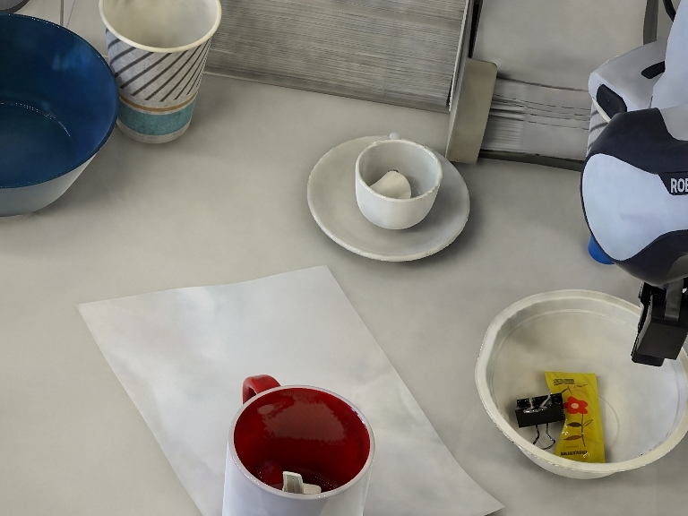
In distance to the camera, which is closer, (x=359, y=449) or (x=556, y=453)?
(x=359, y=449)

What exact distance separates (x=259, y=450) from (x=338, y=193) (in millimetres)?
265

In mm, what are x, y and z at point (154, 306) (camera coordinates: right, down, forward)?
(-135, 35, 1757)

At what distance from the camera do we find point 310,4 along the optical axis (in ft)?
6.048

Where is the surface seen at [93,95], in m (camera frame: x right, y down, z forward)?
(-0.185, -0.120, 1.822)

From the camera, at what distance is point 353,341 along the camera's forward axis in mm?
1755

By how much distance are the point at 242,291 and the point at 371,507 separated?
0.661ft

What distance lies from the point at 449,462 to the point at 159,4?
0.415 meters

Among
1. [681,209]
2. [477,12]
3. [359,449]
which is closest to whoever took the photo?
[681,209]

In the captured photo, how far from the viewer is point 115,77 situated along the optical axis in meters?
1.814

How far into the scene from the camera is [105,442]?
1681mm

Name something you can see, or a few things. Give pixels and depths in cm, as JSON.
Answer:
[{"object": "small white cup", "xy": [426, 170], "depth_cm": 181.1}]

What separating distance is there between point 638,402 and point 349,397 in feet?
0.672

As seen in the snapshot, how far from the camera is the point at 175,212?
1.815 metres

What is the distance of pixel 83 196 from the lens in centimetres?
181.6

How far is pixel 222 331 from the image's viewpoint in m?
1.749

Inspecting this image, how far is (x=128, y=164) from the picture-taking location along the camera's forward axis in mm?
1840

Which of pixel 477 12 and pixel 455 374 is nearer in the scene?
pixel 455 374
